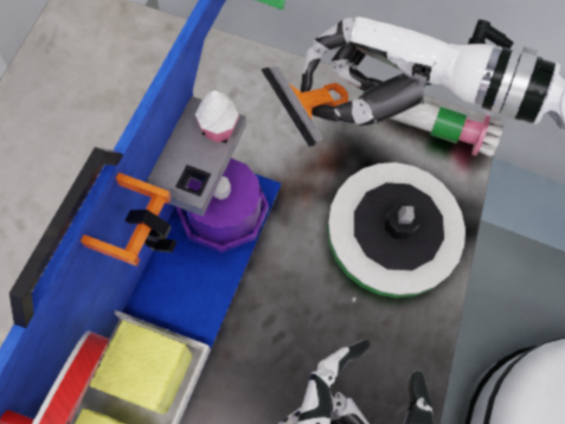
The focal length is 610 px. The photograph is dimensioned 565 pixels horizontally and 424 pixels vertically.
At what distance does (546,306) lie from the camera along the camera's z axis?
138.1 cm

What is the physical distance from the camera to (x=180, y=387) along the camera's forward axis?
22.02 inches

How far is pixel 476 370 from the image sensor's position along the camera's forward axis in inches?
52.04

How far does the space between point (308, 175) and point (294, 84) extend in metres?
0.112

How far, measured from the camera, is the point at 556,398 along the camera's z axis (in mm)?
1008

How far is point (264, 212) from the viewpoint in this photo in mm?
610

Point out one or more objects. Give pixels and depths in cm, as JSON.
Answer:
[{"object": "purple cylinder", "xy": [226, 232], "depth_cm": 58.1}, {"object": "round brush", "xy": [483, 139], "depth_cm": 63.3}, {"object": "green-white disc", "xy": [347, 244], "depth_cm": 60.4}, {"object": "cone brush", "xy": [216, 119], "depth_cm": 48.3}, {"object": "red disc", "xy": [53, 423], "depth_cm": 35.8}, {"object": "squeegee", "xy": [303, 107], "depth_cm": 55.2}]

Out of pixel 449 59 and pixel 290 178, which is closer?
pixel 449 59

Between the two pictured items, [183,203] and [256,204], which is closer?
[183,203]

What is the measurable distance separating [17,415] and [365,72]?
114.4cm

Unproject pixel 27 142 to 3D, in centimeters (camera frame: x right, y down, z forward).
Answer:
(-25.6, -7.0, 64.2)

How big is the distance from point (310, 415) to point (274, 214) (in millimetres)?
266

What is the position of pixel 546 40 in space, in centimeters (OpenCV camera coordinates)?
(49.0, -31.8, 109.6)

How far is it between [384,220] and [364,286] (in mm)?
68

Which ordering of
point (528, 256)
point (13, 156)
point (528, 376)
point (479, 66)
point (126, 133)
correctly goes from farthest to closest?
1. point (528, 256)
2. point (528, 376)
3. point (13, 156)
4. point (479, 66)
5. point (126, 133)

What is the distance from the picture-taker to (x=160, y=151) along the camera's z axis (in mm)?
508

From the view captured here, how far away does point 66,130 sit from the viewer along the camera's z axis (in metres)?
0.649

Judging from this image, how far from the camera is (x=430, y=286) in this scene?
0.593 meters
